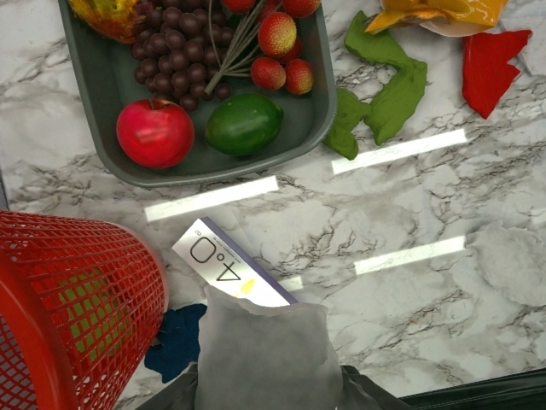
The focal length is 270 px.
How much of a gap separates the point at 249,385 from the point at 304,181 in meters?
0.281

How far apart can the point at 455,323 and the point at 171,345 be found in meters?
0.350

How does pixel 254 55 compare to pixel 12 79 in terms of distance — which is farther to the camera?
pixel 12 79

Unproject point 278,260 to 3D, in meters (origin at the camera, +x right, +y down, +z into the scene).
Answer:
(0.007, 0.070, 0.345)

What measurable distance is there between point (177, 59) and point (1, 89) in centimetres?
25.3

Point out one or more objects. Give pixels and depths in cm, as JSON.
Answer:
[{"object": "green oval fruit", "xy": [255, 128], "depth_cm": 27.7}, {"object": "red basket", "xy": [95, 244], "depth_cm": 23.4}, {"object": "red apple", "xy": [171, 142], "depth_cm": 27.4}]

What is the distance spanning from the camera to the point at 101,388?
6.90 inches

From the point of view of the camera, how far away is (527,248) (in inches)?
12.58

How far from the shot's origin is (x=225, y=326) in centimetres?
7.4

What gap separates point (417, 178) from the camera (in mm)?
340

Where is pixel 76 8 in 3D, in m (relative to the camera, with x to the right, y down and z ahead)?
(-0.191, -0.190, 0.266)

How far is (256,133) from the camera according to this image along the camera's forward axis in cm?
28.0

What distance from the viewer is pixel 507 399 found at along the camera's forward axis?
341 millimetres

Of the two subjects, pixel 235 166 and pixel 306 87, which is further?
pixel 235 166

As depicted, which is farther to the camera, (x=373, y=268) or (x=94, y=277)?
(x=373, y=268)

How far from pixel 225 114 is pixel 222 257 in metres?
0.152

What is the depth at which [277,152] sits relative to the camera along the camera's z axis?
33.7 centimetres

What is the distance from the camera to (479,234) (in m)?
0.328
